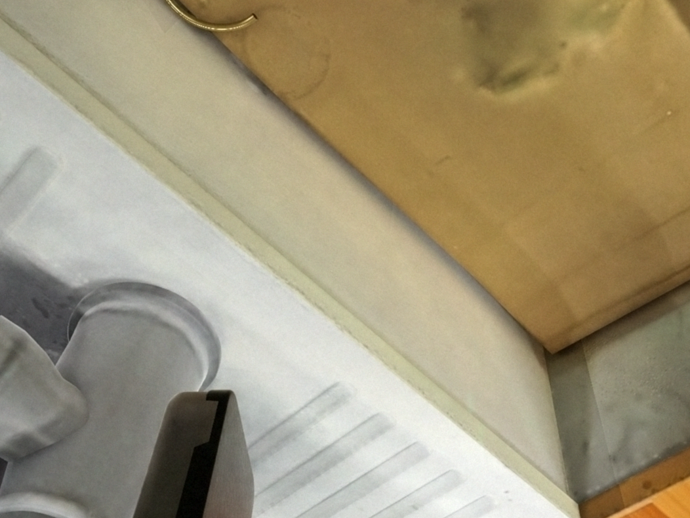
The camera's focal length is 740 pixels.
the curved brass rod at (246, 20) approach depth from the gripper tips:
0.203 m.
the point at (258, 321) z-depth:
0.224 m.
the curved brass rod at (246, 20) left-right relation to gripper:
Left.
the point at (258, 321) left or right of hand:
Left.
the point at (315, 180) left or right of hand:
Left.
